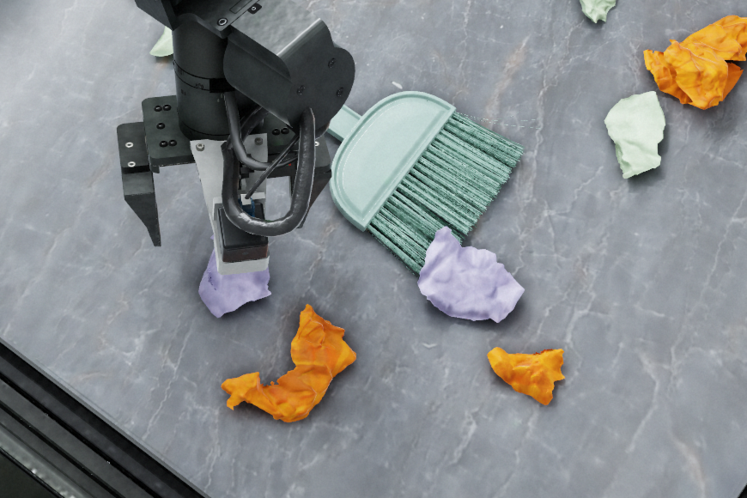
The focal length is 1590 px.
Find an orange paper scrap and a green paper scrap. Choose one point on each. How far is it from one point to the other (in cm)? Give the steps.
Orange paper scrap: pixel (307, 383), depth ≈ 112.1 cm
Green paper scrap: pixel (641, 124), depth ≈ 121.1 cm
Offset across the image ≈ 31.8 cm
Depth offset = 121.1 - 112.1 = 9.0 cm
Straight-line distance = sqrt(offset across the image^2 + depth offset^2) = sqrt(31.8^2 + 9.0^2) = 33.0 cm
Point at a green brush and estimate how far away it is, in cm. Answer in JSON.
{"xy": [396, 125], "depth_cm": 119.8}
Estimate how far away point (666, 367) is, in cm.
115.5
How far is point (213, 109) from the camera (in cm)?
102.4
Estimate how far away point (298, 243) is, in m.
1.173
